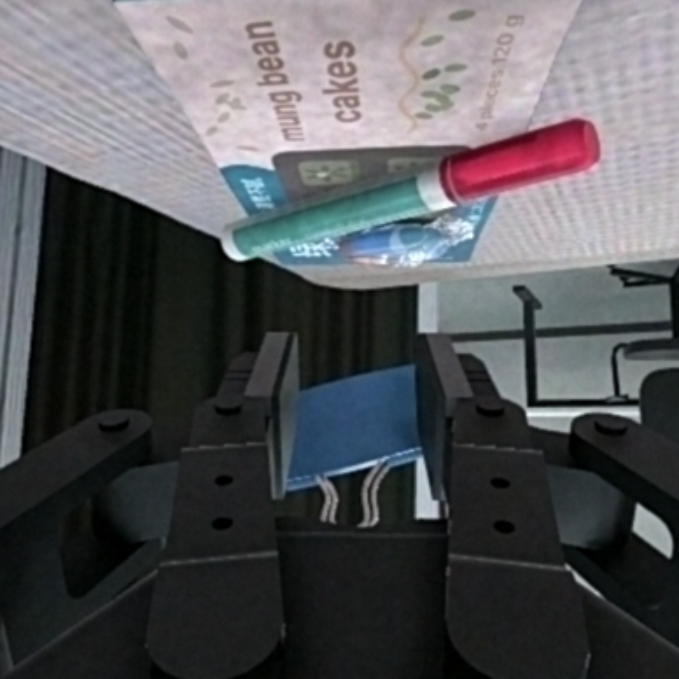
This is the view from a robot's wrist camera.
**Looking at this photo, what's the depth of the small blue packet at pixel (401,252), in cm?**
I'd say 26.8cm.

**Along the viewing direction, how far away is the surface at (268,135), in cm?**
18.9cm from the camera.

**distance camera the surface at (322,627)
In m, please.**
Somewhere near 0.071m.

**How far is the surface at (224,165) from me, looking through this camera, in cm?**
21.0cm.

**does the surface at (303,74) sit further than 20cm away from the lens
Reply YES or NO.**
NO

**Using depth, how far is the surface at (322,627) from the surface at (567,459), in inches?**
Straight line: 2.2in.

